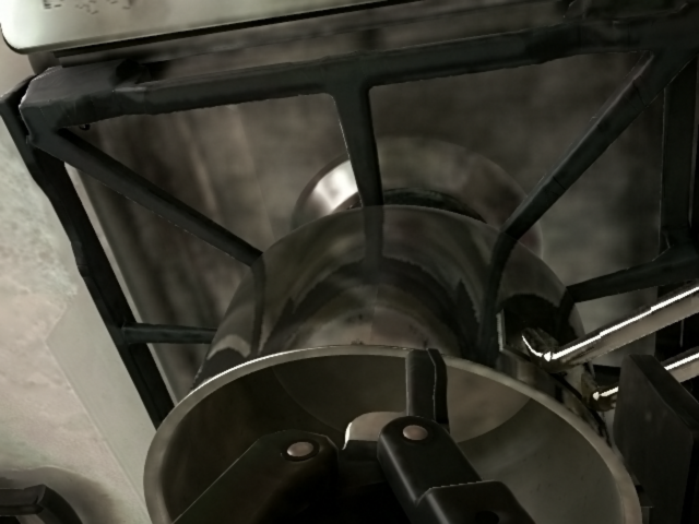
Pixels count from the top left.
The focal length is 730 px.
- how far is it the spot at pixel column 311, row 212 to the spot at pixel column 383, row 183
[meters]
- In the real scene, the spot at pixel column 311, row 212 and the spot at pixel column 383, row 183 are separated by 0.045 m, point to point.
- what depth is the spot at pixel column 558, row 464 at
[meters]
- In this image, the depth of the spot at pixel column 558, row 464 is roughly 0.324 m.
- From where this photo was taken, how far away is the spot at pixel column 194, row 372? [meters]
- The distance from the camera to the spot at pixel column 194, row 372 is 0.426 m.
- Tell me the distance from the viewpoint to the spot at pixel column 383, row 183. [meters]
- The spot at pixel column 383, row 183 sits 0.370 m from the camera.
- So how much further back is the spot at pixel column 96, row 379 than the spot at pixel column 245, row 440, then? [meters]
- The offset in depth of the spot at pixel column 96, row 379 relative to the spot at pixel column 245, row 440 is 0.110 m.
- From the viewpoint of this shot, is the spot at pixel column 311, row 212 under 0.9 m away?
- yes
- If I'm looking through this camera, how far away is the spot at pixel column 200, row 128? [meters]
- Relative to the camera, the spot at pixel column 200, row 128 sits at a depth of 0.375 m.
